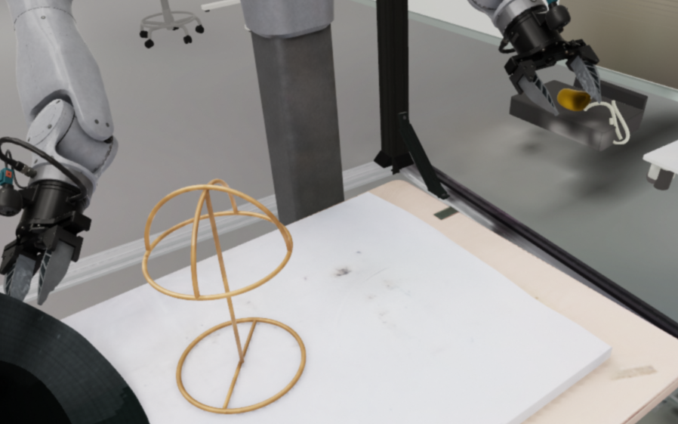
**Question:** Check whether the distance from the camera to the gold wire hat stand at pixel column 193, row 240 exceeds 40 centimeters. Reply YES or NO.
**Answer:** YES

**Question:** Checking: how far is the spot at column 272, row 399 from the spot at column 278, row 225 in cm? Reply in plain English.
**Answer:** They're about 21.6 centimeters apart.

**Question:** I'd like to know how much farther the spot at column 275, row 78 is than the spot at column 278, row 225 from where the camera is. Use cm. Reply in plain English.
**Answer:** Looks like 46.4 centimeters.

